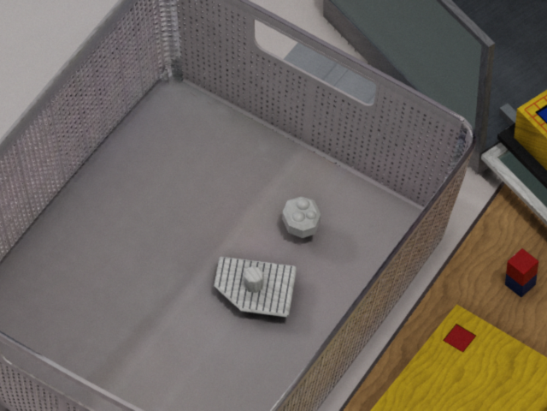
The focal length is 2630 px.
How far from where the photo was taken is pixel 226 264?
194.8cm

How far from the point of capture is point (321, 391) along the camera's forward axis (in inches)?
73.87

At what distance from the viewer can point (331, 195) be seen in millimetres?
2001

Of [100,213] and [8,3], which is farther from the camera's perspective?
[8,3]

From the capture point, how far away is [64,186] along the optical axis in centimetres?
200.3

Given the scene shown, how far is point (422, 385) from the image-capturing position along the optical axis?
189.9cm

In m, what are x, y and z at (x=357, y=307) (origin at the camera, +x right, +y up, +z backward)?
(0.058, -0.070, -1.809)

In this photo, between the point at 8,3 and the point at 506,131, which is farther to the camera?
the point at 8,3

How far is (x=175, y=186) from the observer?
78.90 inches

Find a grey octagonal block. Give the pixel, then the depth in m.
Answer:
(296,217), 1.954 m

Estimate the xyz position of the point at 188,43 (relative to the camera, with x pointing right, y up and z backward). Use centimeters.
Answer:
(-6.5, 12.5, -202.4)

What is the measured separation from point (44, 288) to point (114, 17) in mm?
208

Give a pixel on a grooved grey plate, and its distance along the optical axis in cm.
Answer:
[261, 293], 193.4 cm

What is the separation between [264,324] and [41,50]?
0.316m

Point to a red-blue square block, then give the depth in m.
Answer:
(520, 280), 1.937 m

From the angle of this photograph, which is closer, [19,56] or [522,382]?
[522,382]

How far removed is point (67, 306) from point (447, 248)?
28.8cm

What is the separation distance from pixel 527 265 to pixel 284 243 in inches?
7.27

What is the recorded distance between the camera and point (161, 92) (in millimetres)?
2053

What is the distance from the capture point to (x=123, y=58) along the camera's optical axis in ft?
6.542
